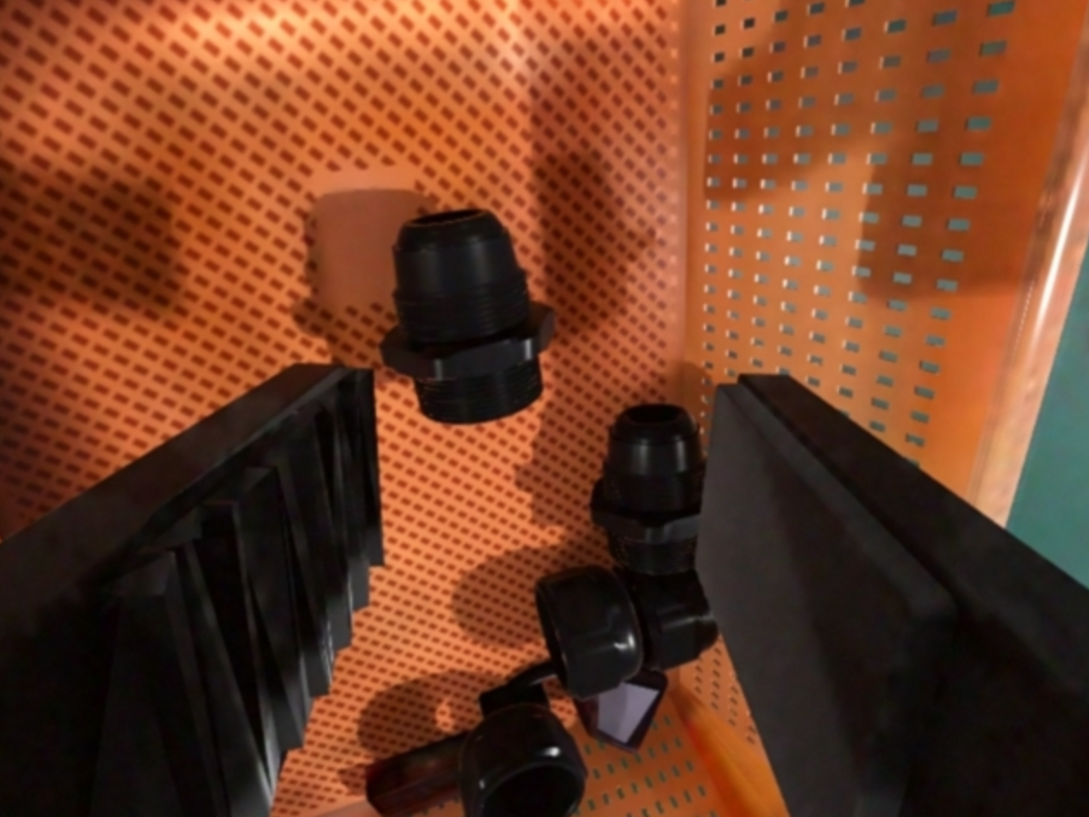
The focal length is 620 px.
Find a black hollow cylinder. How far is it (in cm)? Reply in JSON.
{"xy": [528, 790], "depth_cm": 22.1}
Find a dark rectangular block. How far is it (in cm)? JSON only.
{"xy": [409, 793], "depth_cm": 22.0}
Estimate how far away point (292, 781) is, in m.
0.218
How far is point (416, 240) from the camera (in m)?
0.134
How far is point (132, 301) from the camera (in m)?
0.146
